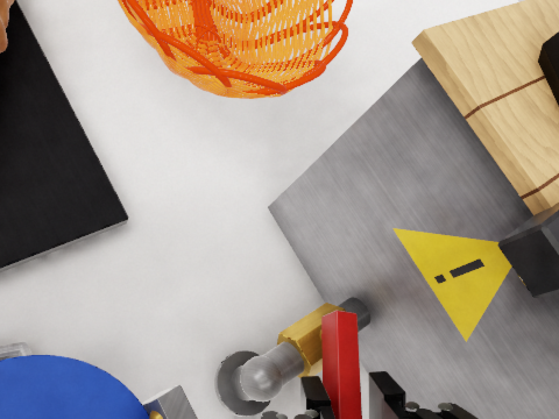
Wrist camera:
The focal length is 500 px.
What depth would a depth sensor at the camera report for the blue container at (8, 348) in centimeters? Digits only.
17.2
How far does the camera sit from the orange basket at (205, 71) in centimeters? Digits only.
20.9
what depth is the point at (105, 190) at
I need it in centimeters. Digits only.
21.0
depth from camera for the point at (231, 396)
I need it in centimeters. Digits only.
20.1
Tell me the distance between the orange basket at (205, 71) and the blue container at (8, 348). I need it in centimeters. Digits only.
13.1
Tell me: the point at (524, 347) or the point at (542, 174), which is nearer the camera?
point at (542, 174)
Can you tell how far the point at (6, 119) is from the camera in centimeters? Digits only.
20.3
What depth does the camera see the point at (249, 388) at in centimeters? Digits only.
18.6
